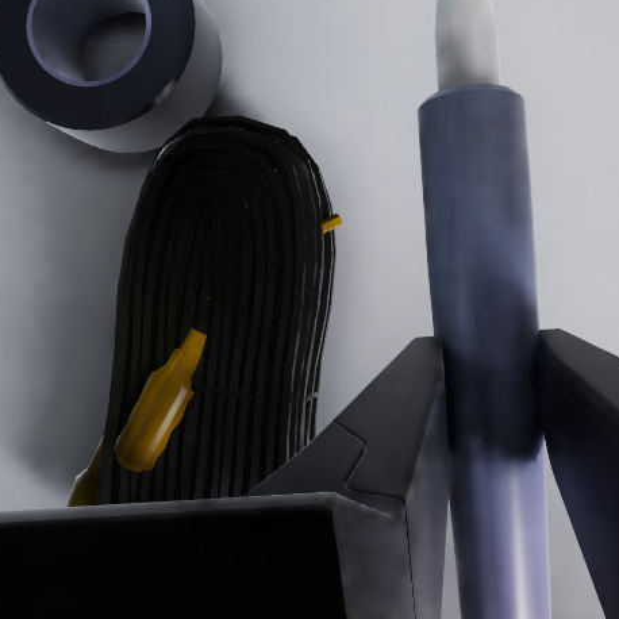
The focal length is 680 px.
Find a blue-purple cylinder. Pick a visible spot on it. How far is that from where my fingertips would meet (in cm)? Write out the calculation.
Where the fingertips would meet: at (477, 365), depth: about 11.0 cm
Blue-purple cylinder: at (493, 133), depth: about 9.9 cm
Forward = object depth - fingertip depth = 9.9 - 11.0 = -1.1 cm
Right of the fingertips: about 0.1 cm
Down from the fingertips: about -3.5 cm
Straight-line distance = sqrt(forward^2 + right^2 + down^2) = sqrt((-1.1)^2 + 0.1^2 + (-3.5)^2) = 3.7 cm
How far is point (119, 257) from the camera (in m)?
0.18
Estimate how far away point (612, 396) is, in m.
0.08
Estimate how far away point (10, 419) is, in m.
0.18
